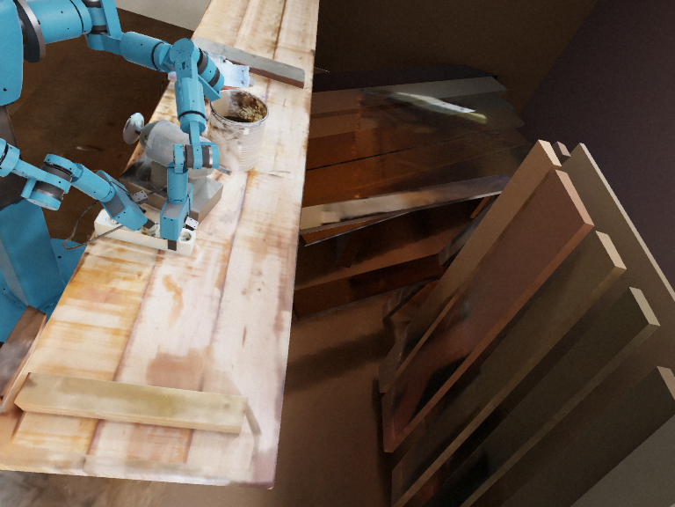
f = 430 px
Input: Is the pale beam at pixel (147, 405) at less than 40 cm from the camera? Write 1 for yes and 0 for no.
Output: 0
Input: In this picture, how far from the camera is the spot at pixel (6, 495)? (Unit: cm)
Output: 155.4 cm.
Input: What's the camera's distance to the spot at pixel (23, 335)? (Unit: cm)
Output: 96.7 cm.
